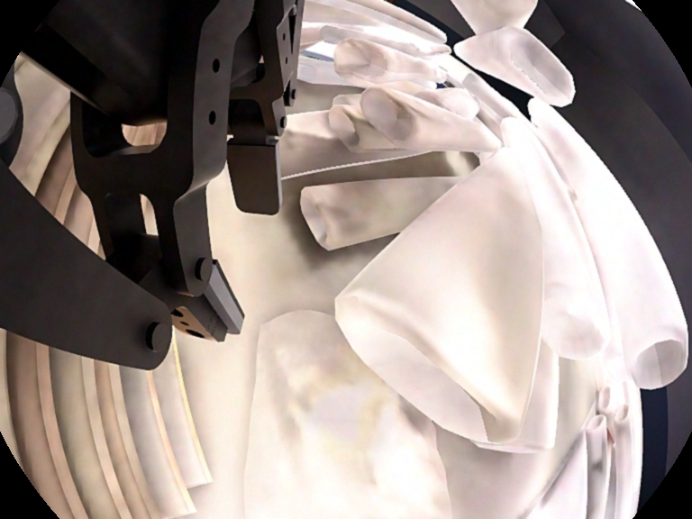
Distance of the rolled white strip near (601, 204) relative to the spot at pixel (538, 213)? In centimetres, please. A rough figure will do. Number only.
6

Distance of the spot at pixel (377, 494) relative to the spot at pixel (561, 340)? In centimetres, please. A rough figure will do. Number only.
17

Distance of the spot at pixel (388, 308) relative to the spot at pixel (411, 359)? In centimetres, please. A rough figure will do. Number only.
3

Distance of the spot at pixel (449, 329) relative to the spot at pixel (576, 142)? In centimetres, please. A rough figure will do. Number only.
23

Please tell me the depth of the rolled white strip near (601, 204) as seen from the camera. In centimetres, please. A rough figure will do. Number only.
11

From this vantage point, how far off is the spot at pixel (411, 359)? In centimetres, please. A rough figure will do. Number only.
9

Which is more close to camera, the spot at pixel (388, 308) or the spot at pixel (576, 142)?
spot at pixel (388, 308)

